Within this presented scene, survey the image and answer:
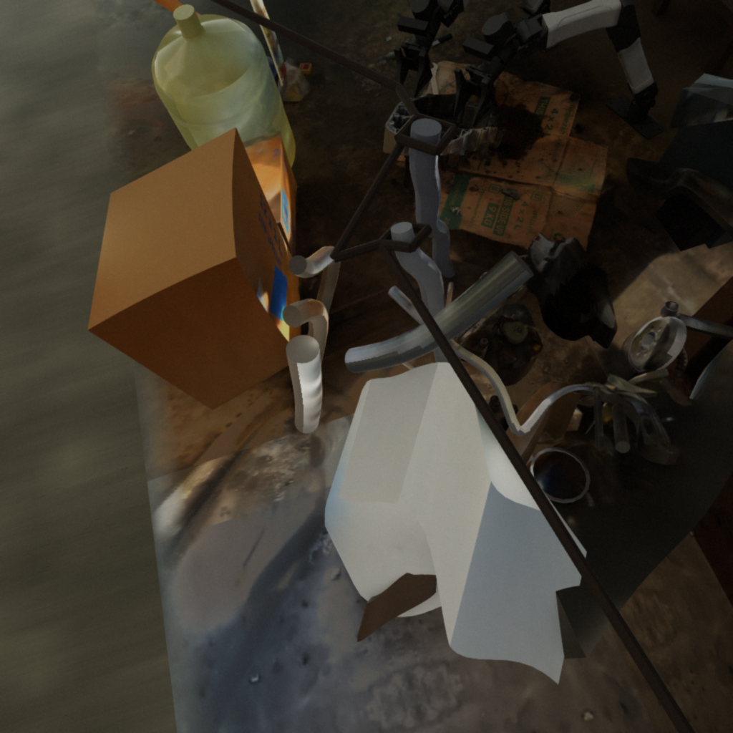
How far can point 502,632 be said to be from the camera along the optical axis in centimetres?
77.2

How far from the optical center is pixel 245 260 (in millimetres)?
925

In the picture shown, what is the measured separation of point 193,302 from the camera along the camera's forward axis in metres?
0.900

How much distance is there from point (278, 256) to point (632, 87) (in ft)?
3.897

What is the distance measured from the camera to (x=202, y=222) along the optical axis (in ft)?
2.870

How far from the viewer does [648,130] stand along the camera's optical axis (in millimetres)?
1495

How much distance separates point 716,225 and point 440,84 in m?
1.022

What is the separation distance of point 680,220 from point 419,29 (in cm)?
91.1

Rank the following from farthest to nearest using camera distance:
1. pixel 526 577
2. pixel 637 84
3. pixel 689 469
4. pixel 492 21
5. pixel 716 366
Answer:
pixel 637 84 > pixel 492 21 > pixel 716 366 > pixel 689 469 > pixel 526 577

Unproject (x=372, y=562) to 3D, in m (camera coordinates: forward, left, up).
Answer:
(0.994, -0.013, -0.423)

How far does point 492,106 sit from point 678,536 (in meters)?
1.156

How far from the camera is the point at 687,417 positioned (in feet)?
3.438

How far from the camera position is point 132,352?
92.8 centimetres

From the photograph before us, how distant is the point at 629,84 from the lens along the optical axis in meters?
1.405

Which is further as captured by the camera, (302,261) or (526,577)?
(302,261)

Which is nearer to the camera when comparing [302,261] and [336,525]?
[302,261]

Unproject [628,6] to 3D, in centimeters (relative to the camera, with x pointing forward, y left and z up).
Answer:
(114.1, -64.9, 89.3)

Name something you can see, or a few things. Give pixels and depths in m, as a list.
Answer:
- orange cardboard box (200, 238): 0.862 m
- dark brown scrap (383, 610): 0.996 m
